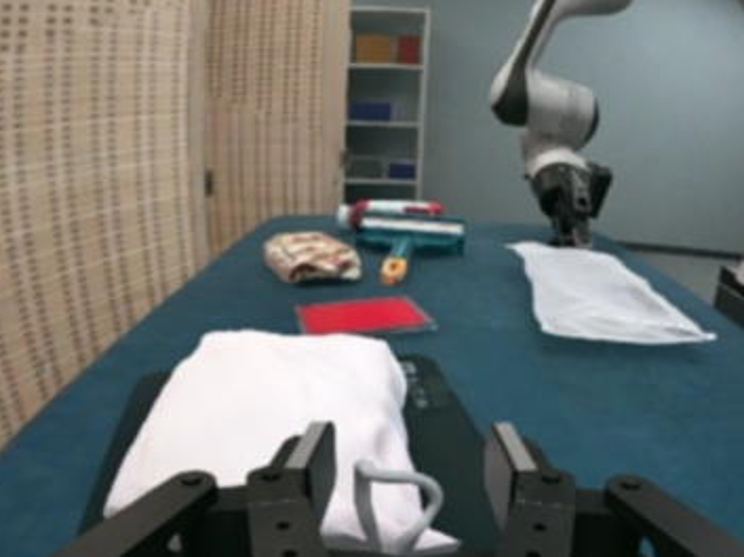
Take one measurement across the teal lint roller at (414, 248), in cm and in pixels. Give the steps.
Physical size ≈ 16.6 cm
Edges: (356, 245), (463, 252)
Size in pixels = √((463 - 356)² + (252 - 245)²) = 107 px
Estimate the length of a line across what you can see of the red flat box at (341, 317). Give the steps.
Physical size ≈ 11.2 cm
Edges: (303, 322), (412, 309)
Size in pixels = √((412 - 303)² + (322 - 309)²) = 110 px
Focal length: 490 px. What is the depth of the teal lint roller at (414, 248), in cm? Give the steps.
Distance = focal length · physical size / size in pixels = 490 · 16.6 / 107 = 76.0 cm
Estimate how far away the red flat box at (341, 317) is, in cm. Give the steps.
Distance = focal length · physical size / size in pixels = 490 · 11.2 / 110 = 49.9 cm
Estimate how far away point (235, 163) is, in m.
1.009
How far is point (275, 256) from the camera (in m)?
0.627
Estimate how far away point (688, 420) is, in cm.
34.3
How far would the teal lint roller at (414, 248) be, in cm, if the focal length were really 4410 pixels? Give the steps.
Distance = focal length · physical size / size in pixels = 4410 · 16.6 / 107 = 684.2 cm
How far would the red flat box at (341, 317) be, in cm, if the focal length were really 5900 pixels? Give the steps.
Distance = focal length · physical size / size in pixels = 5900 · 11.2 / 110 = 600.7 cm
